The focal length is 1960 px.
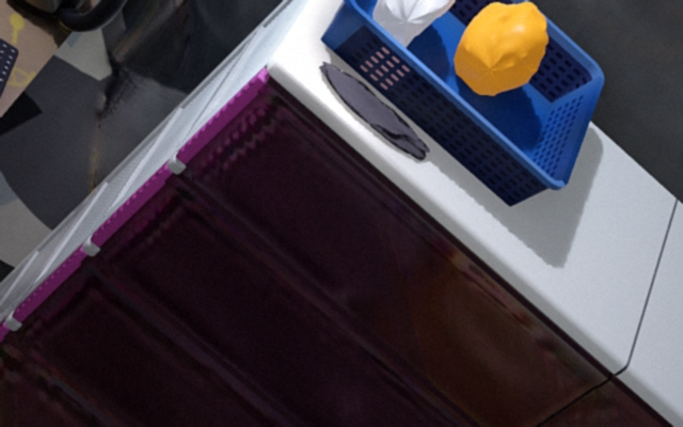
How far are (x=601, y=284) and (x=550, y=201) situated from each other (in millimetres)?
130

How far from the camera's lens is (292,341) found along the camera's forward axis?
265.0 centimetres

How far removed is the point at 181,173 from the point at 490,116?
416mm

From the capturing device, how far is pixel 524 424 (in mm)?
2620

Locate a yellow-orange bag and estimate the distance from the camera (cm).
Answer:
(515, 41), 252.5 cm

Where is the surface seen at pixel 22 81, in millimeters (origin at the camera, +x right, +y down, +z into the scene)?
(-428, -177, 2637)

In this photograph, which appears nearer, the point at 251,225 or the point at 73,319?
the point at 251,225

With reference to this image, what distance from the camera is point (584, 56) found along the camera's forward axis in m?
2.679

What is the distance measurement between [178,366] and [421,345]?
364 millimetres

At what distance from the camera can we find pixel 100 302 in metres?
2.709

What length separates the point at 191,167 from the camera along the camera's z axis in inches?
99.61

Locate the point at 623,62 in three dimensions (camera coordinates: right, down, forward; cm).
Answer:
(40.0, -21.4, 278.2)

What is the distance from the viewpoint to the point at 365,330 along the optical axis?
260.7cm

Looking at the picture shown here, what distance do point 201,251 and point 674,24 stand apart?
730mm

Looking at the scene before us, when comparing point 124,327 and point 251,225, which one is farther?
point 124,327

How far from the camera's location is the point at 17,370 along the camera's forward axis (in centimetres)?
283.2

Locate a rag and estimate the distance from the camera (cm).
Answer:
(411, 141), 245.2 cm

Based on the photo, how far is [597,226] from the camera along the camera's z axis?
8.643ft
